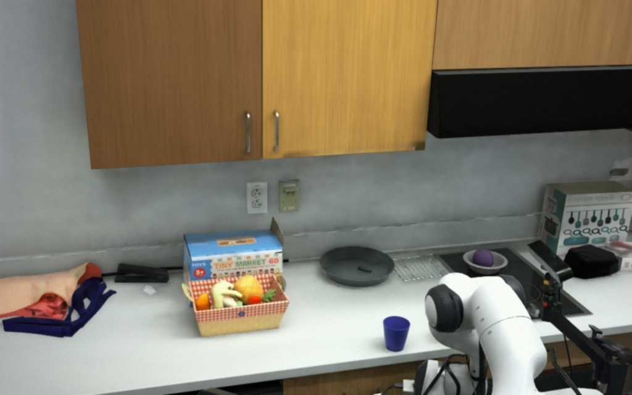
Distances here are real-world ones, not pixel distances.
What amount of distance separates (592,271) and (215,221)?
1.281 meters

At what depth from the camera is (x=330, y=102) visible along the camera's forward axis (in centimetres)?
196.2

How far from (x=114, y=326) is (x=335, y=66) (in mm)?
973

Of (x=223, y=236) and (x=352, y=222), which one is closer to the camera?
(x=223, y=236)

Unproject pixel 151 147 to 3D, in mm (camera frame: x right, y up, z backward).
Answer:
(-430, 130, -1876)

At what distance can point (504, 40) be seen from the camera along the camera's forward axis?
2.030 metres

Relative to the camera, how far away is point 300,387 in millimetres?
1945

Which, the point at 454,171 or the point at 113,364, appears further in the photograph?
the point at 454,171

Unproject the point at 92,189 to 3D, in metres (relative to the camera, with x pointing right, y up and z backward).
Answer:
(-0.698, 0.026, -2.244)

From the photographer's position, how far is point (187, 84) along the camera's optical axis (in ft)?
6.043

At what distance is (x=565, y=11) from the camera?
2048mm

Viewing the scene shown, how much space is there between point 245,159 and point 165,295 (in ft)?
1.888

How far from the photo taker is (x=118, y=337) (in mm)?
2020

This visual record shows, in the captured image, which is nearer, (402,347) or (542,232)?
(402,347)

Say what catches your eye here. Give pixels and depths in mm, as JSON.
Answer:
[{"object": "pale yellow toy food", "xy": [215, 293], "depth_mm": 2020}, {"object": "black stapler", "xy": [151, 271], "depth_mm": 2307}, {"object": "dark blue cloth", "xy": [92, 289], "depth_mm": 2245}, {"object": "dark round shallow dish", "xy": [342, 260], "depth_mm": 2508}]

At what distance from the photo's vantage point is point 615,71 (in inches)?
83.45

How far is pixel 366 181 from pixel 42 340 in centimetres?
115.1

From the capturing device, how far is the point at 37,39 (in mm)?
2047
